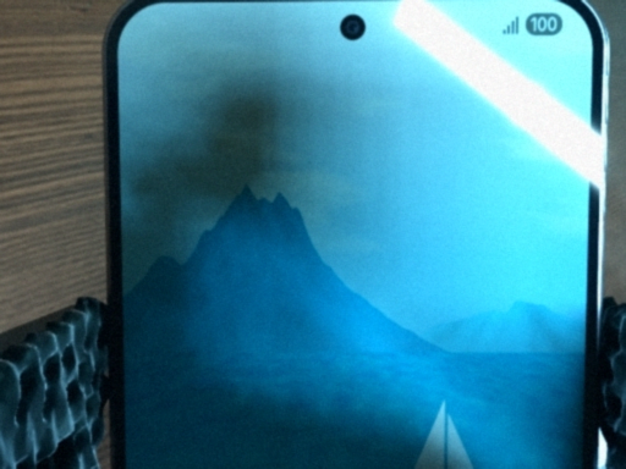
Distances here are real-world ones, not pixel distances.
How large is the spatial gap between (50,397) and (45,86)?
0.473 feet

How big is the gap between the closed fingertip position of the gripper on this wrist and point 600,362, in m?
0.036

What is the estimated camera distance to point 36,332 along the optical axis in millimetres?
82

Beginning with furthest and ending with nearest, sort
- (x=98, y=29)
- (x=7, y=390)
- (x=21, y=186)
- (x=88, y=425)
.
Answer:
(x=98, y=29) → (x=21, y=186) → (x=88, y=425) → (x=7, y=390)

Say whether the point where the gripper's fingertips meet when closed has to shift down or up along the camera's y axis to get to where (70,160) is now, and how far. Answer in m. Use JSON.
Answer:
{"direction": "up", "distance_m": 0.037}

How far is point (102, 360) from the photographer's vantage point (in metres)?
0.101

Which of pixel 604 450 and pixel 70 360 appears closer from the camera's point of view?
pixel 70 360

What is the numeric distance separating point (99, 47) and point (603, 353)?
17.7 cm

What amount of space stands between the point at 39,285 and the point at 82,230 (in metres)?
0.021

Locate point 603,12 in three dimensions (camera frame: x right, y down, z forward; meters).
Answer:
(0.241, -0.184, 0.580)

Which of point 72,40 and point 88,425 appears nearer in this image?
point 88,425

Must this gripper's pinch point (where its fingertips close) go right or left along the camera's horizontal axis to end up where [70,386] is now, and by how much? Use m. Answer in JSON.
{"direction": "left", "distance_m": 0.037}

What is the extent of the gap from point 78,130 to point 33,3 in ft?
0.125

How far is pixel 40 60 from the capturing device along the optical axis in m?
0.203

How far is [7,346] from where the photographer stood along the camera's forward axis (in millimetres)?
76

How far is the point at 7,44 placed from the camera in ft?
0.645

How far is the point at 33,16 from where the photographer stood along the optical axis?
20.3 centimetres

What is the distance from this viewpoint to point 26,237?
0.638 ft

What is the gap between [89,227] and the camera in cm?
20.9

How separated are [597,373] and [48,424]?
7.3 cm

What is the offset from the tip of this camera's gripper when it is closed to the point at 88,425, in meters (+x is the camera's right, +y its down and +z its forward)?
(-0.036, 0.010, -0.010)

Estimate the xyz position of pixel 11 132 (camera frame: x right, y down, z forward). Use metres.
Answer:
(-0.084, -0.028, 0.195)

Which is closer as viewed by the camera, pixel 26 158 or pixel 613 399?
pixel 613 399

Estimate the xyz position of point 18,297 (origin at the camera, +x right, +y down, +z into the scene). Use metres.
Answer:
(-0.080, 0.017, 0.191)

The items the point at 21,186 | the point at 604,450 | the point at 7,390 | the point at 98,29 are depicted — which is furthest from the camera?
the point at 604,450

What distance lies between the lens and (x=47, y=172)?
0.660 feet

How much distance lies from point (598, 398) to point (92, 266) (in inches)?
6.01
